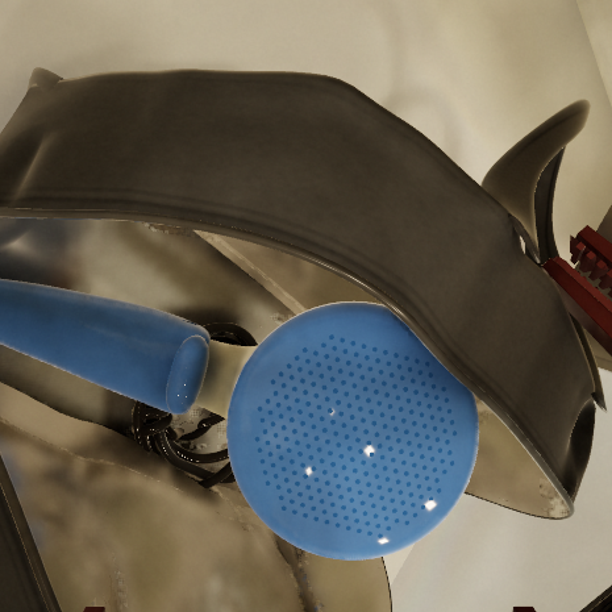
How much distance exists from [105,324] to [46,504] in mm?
61

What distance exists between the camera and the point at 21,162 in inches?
7.47

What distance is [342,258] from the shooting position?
0.15 meters

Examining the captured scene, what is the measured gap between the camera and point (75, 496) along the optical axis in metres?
0.23

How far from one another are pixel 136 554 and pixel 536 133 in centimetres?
20.2

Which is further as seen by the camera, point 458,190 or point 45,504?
point 45,504

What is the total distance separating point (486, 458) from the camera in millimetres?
313

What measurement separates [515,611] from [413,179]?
0.09 m

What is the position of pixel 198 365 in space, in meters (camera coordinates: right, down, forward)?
(-0.033, 0.018, 0.204)

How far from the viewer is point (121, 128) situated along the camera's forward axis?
172 millimetres

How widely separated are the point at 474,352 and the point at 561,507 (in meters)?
0.12

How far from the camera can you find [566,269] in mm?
208

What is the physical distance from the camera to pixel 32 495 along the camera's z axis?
8.27 inches

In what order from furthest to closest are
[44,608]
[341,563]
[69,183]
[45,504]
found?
[341,563] → [45,504] → [69,183] → [44,608]

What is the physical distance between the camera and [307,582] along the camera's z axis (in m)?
0.32

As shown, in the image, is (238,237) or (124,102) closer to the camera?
(238,237)

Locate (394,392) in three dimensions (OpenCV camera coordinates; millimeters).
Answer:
(24, 24, 183)

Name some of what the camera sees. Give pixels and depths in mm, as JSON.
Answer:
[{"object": "black coiled cord", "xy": [150, 424], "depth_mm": 289}]
